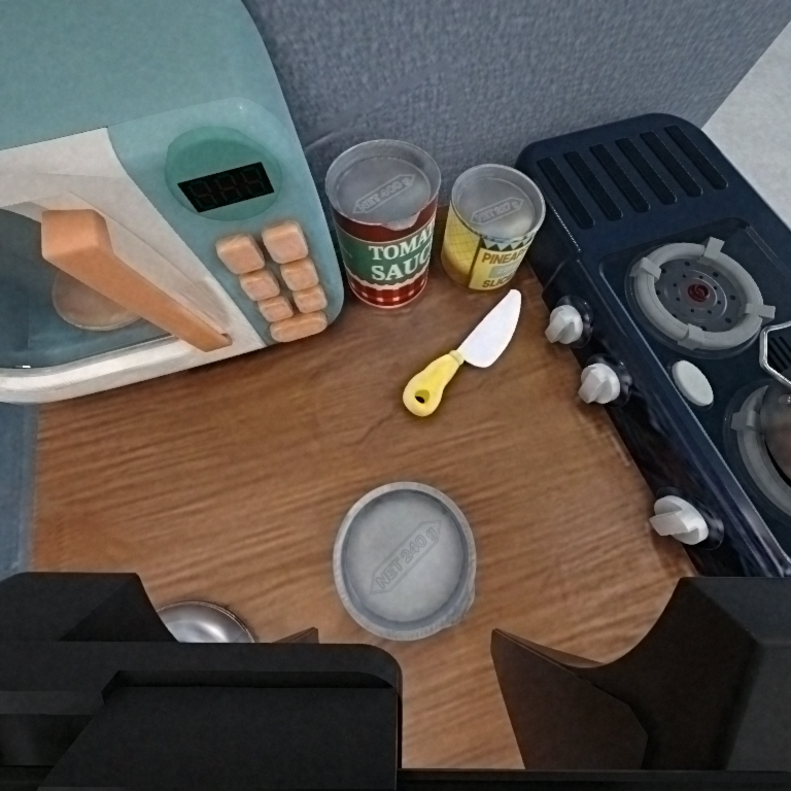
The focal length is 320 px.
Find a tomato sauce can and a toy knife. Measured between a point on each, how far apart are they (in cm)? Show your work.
Tomato sauce can: at (376, 279), depth ≈ 21.7 cm
Toy knife: at (494, 332), depth ≈ 24.2 cm
Difference in the image plane ≈ 9.3 cm
Depth difference = 24.2 - 21.7 = 2.5 cm
Distance = sqrt(difference in the image plane^2 + depth difference^2) = sqrt(9.3^2 + 2.5^2) = 9.6 cm
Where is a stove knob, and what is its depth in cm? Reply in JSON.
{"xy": [682, 517], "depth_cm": 18.1}
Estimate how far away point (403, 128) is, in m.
0.227
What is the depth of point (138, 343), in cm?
20.9
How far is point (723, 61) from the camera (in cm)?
25.4
